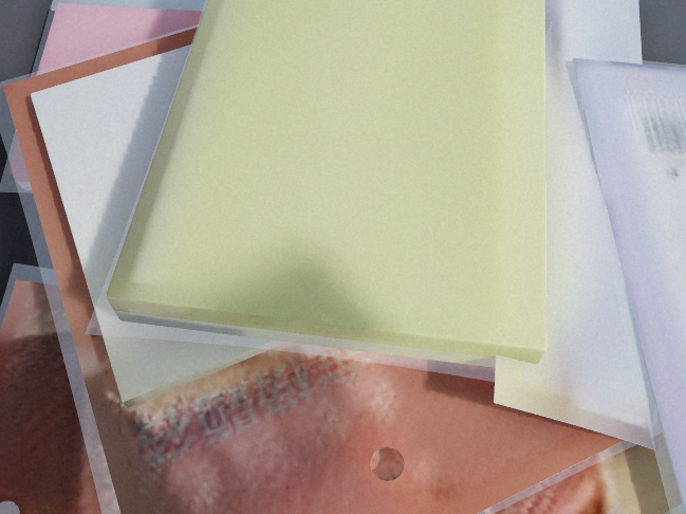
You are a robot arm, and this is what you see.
Distance from the end of the fingers to the yellow note pack seen at x=423, y=214, please. In centimetres, please. Leave out the unit.
5.3
For alignment with the spot at x=272, y=151, what lateral step should the arm take, in centimetres? Leave out the unit. Positive means left.
2.2
From the jaws, how far left or right is the spot at x=650, y=311, in centimetres? Leave out the unit. Count left as positive.
-5.1
if the hand moves 8 cm straight ahead, does it still fall short of the spot at x=302, y=368
Nope
How far left or right should I steer the arm to line up with the spot at x=302, y=368, in centimetres? Leave out the unit. Use signs: + is left.
1.5
Quick one: in the hand's frame, is the spot at x=272, y=151 up or down from the tool line, and how far, in centimetres? Leave out the unit. Count up as positive.
0.5
Forward gap along the gripper's axis between gripper tips and the spot at x=272, y=151, in centimetres? Leave out the unit.
6.4
